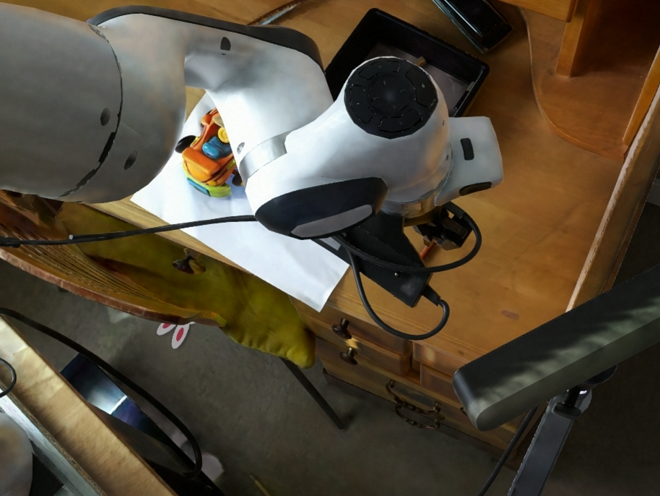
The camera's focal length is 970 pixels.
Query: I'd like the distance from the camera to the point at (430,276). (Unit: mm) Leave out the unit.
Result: 876
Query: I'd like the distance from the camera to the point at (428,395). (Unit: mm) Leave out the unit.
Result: 1477
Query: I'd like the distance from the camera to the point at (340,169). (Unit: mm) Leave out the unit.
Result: 754
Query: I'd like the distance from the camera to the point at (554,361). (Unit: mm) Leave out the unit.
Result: 551
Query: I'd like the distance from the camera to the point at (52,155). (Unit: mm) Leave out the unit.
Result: 542
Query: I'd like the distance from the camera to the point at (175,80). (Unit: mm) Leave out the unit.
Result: 623
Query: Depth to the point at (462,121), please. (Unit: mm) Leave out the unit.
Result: 875
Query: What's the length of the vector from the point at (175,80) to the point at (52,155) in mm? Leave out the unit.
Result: 113
